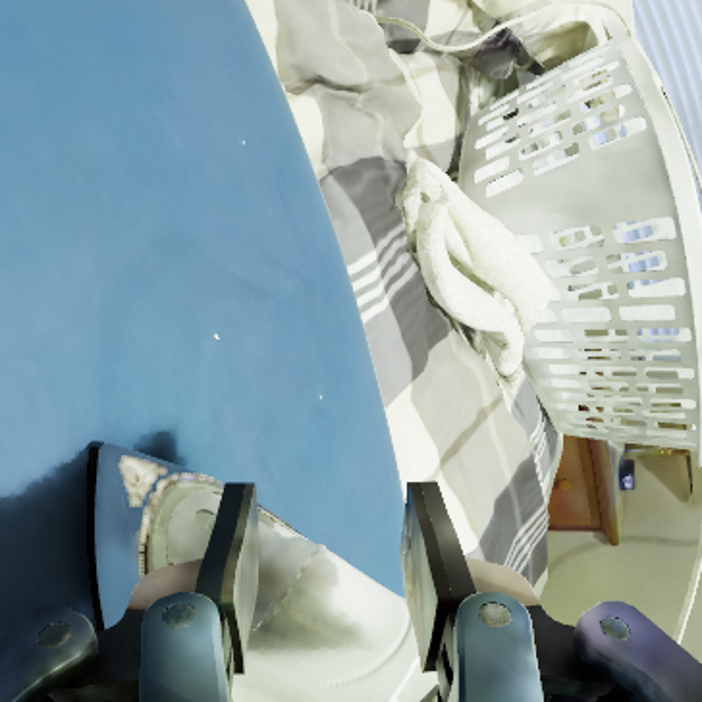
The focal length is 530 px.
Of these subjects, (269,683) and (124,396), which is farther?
(124,396)

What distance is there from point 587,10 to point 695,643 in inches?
69.51

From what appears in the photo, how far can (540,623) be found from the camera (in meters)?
0.075

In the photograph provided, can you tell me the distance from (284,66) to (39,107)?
213 mm

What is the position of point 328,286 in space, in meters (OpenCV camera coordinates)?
(-0.010, -0.030, 0.247)

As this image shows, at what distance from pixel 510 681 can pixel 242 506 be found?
62mm

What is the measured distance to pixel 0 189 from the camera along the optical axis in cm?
12.0

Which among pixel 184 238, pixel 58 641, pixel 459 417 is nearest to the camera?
pixel 58 641

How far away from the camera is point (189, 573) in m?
0.084

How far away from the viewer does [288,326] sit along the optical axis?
0.218m

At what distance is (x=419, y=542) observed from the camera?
9.7cm

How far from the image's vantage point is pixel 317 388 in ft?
0.754

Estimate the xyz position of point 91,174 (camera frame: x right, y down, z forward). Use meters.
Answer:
(-0.079, -0.057, 0.147)

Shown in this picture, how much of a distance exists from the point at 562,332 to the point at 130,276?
908 millimetres

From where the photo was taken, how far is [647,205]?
417 mm

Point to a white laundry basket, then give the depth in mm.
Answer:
(664,195), 403 mm

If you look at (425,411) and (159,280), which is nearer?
(159,280)

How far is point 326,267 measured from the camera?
24.8cm
